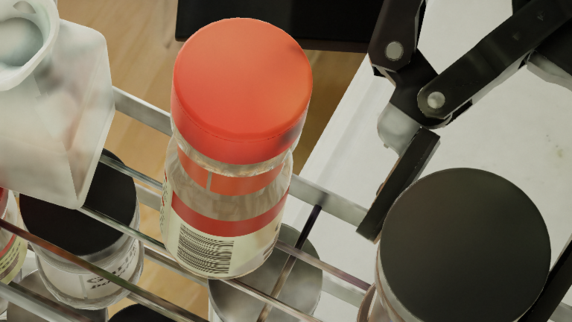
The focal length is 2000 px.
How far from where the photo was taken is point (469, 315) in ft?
1.885

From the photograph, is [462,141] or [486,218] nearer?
[486,218]

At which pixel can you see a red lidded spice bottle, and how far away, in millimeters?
(213, 196), 667 millimeters

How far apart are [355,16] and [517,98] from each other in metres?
0.876

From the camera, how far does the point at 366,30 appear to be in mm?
2335

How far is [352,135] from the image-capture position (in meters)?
1.468

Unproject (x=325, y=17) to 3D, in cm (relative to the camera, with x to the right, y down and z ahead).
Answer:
(4.6, -16.8, 233.8)

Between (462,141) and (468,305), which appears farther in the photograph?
(462,141)

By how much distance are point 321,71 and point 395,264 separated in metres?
1.914

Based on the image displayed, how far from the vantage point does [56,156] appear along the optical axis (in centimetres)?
66.1

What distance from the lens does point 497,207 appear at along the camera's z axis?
23.03 inches

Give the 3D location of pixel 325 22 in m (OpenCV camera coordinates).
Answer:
(0.047, -0.162, 2.336)

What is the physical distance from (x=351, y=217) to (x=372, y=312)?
0.279 feet

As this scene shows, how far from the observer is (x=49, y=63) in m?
0.636

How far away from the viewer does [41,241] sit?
0.728 meters

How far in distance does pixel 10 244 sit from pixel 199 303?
5.265ft

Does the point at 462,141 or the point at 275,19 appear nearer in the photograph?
the point at 462,141

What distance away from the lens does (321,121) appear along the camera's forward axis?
8.105ft
